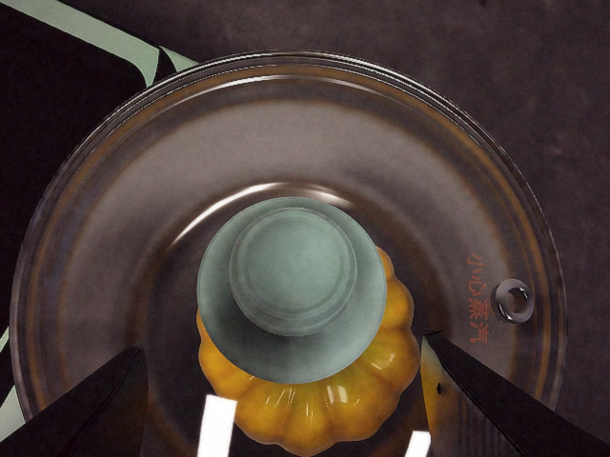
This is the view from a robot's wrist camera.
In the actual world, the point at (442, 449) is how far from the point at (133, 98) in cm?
14.1
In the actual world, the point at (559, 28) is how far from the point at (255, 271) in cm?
31.1
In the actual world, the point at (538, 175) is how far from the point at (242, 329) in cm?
24.4
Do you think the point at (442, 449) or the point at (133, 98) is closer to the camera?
point at (442, 449)
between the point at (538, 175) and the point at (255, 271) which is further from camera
point at (538, 175)
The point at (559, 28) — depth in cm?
38.5
